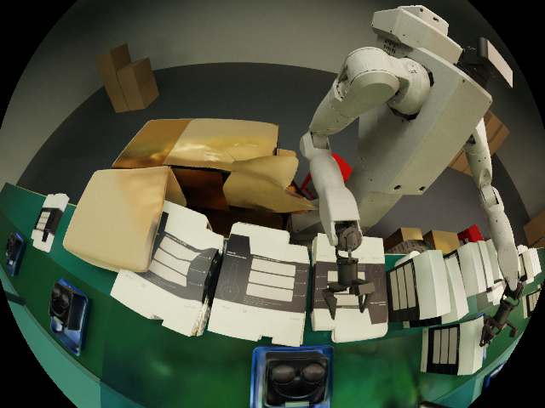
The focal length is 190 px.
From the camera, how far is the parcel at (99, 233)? 51 centimeters
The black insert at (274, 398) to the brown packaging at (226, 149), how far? 94 centimeters
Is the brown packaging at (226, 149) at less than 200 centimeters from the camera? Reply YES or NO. YES
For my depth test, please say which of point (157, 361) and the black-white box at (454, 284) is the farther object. point (157, 361)
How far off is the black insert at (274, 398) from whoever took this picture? 39 centimeters
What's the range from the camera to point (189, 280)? 57 centimeters
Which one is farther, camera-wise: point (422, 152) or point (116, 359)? point (116, 359)
